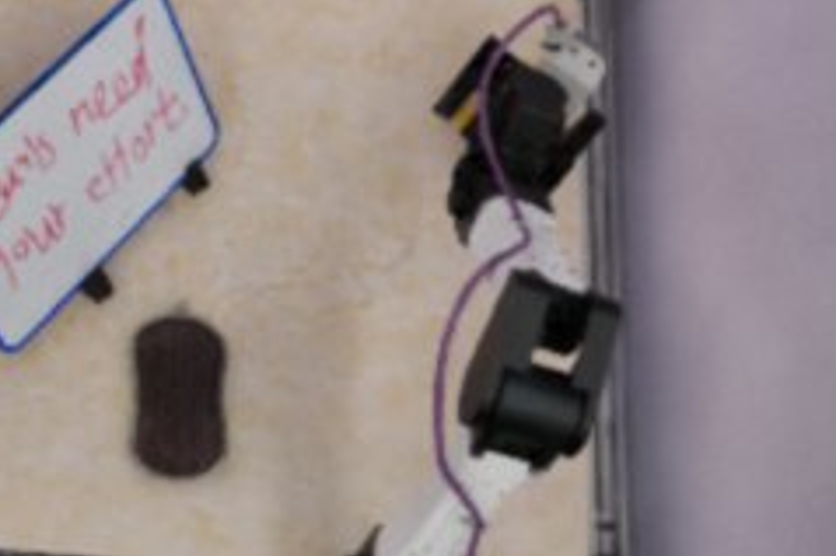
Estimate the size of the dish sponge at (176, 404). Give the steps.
Physical span ≈ 16.6 cm
Endpoints: (176, 304), (176, 482)
Apparent span = 482 − 304 = 178 px
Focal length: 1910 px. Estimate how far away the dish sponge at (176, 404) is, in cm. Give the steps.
Distance from the camera = focal length × physical span ÷ apparent span = 1910 × 16.6 ÷ 178 = 178.1 cm
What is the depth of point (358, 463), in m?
1.80
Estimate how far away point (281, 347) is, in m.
1.82
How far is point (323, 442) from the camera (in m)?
1.79
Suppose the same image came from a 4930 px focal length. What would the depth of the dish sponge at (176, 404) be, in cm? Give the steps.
Distance from the camera = focal length × physical span ÷ apparent span = 4930 × 16.6 ÷ 178 = 459.8 cm
